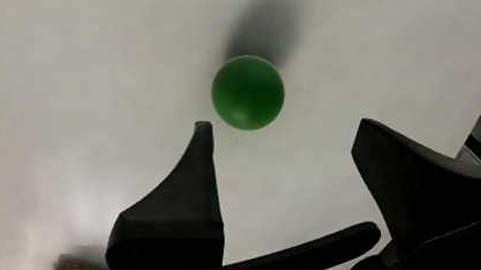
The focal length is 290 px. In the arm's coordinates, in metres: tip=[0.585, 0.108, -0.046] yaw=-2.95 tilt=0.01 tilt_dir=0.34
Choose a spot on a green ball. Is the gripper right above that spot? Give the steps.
Green ball: at (248, 99)
Where the gripper would land: (274, 105)
Error right in the picture ≈ -0.016 m
Error up in the picture ≈ 0.004 m
Picture right, in the arm's axes = (cos(yaw), sin(yaw)) = (cos(-2.95), sin(-2.95)) = (-0.982, -0.190)
Picture up, in the arm's axes = (-sin(yaw), cos(yaw)) = (0.190, -0.982)
Move = error right · picture right + error up · picture up = -0.016 · (-0.982, -0.190) + 0.004 · (0.190, -0.982) = (0.016, -0.001) m
New position = tip + move = (0.585, 0.108) + (0.016, -0.001) = (0.601, 0.107) m
Length of the move = √(0.016² + (-0.001)²) = 0.016 m
Lined up (within 0.02 m)? 0.016 < 0.02, so yes
